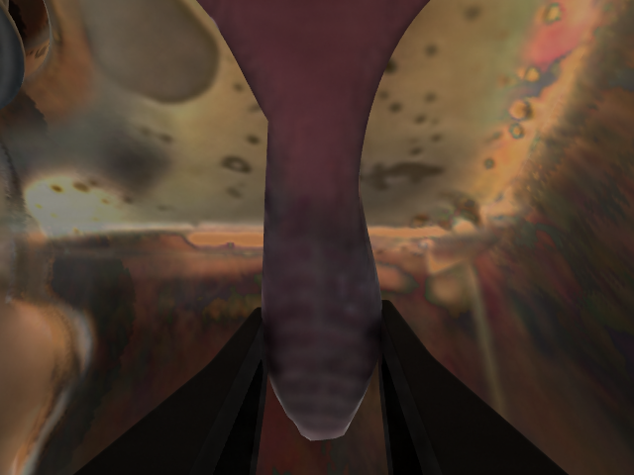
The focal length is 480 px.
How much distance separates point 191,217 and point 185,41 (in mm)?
93

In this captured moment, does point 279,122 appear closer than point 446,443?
No

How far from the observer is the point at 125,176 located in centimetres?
20.9

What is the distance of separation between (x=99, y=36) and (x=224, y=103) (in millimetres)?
44

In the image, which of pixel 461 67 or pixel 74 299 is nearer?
pixel 461 67

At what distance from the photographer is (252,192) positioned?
21.4 centimetres

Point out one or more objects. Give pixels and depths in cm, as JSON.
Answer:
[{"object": "pink squeegee", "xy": [326, 306], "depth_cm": 12.0}]

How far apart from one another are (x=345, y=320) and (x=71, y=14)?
12.8 cm

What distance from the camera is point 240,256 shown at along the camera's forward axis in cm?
24.1

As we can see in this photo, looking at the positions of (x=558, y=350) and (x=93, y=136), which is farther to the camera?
(x=93, y=136)

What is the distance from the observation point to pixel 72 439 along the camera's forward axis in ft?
0.675

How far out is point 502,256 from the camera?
19.5 cm

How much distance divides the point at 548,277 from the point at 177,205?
160 millimetres

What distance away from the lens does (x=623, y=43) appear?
12.3cm

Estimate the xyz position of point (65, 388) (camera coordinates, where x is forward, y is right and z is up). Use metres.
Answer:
(0.217, -0.112, -0.067)

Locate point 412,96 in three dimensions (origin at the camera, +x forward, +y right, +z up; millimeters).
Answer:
(164, 33, 49)

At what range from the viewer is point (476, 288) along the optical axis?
0.668 feet

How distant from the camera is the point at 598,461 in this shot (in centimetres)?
14.4
